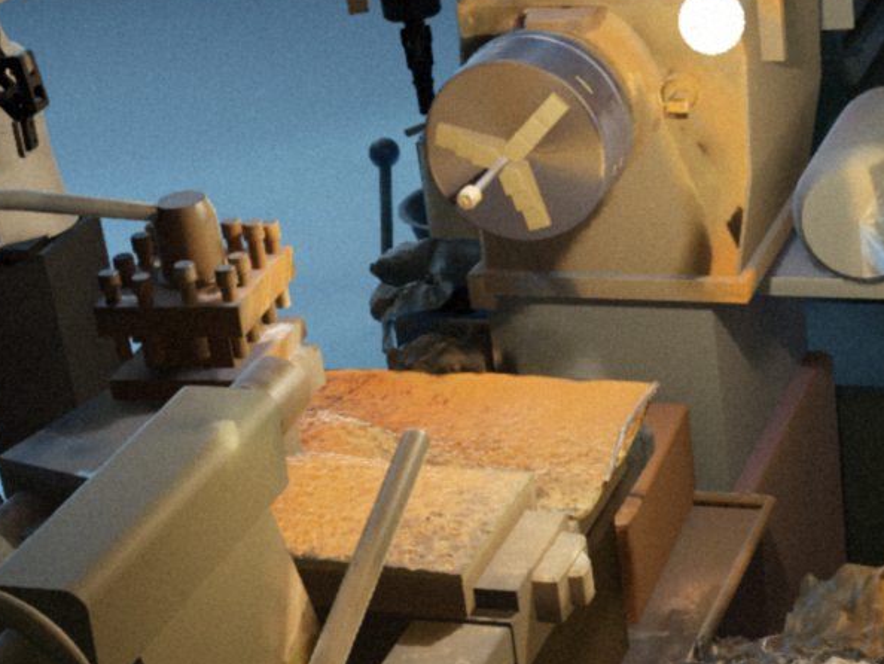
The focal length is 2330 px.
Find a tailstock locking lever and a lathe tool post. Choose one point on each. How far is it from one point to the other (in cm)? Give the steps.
Tailstock locking lever: pixel (375, 545), depth ≈ 192.0 cm
Lathe tool post: pixel (201, 331), depth ≈ 206.4 cm
Offset in the image plane ≈ 25.0 cm
Depth offset = 206.4 − 192.0 = 14.4 cm
Total distance = √(offset in the image plane² + depth offset²) = √(25.0² + 14.4²) = 28.9 cm
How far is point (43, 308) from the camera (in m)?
2.89
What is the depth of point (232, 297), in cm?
205.6
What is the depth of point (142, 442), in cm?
183.2
